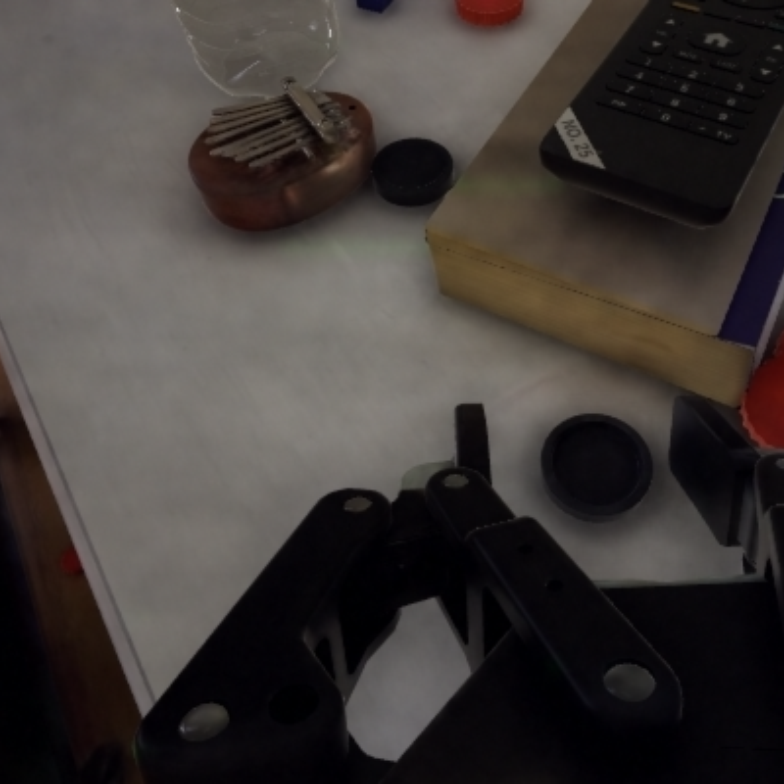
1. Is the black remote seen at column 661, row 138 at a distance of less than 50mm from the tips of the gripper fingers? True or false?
False
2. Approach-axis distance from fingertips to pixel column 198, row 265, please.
82mm
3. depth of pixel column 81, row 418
204mm
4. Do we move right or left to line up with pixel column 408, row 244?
Left
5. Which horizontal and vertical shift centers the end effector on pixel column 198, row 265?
Left by 124mm, up by 31mm
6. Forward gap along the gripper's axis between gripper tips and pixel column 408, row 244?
85mm
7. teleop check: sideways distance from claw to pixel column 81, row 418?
Left by 149mm
